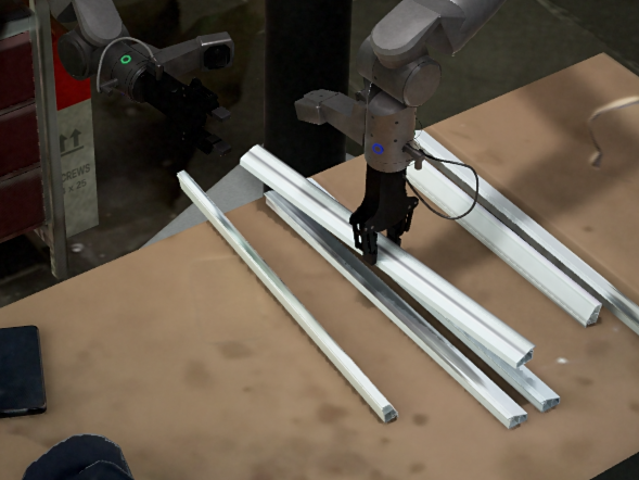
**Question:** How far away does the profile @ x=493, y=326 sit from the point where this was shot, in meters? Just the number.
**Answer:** 2.25

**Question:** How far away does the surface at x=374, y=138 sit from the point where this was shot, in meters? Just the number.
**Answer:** 2.22

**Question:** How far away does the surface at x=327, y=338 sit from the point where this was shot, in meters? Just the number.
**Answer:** 2.30

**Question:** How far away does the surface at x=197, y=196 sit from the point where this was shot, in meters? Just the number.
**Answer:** 2.50

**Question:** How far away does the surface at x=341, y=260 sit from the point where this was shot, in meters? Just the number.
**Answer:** 2.42

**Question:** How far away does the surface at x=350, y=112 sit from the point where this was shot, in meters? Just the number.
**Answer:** 2.28

